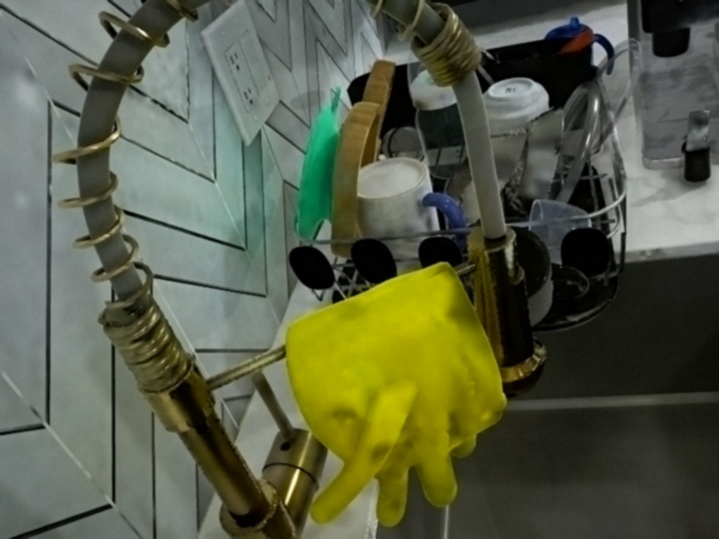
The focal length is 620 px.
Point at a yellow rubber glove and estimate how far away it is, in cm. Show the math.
Location: (432, 345)
Edge pixels: (310, 430), (497, 366)
Size in the image = sqrt((497 - 310)**2 + (430 - 366)**2) = 198 px
True size ~ 11.8 cm
Depth = focal length * true size / size in the image = 620 * 11.8 / 198 = 36.9 cm
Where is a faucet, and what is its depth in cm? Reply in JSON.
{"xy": [158, 383], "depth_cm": 32.6}
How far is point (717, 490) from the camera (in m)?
0.674
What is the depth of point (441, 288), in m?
0.363
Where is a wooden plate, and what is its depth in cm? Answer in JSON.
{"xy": [356, 139], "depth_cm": 55.8}
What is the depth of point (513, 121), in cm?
69.0
